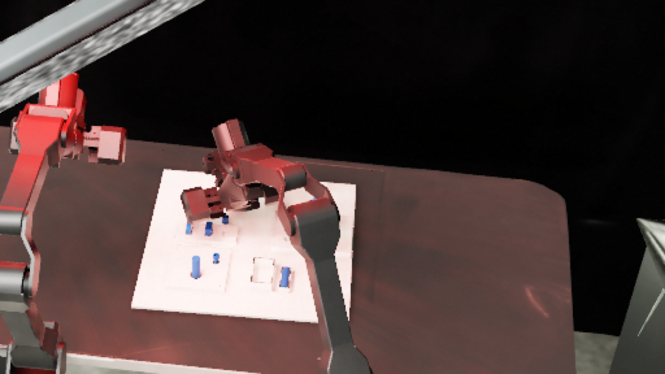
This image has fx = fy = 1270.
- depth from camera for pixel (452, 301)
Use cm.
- 230 cm
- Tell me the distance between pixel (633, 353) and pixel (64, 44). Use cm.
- 173 cm
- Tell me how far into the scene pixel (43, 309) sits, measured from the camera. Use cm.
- 222 cm
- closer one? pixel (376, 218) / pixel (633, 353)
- pixel (376, 218)
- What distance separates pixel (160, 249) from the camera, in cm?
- 235 cm
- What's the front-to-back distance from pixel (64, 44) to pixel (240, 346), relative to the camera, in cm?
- 36 cm
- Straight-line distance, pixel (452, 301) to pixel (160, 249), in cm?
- 55 cm
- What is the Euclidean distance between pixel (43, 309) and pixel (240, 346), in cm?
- 36 cm
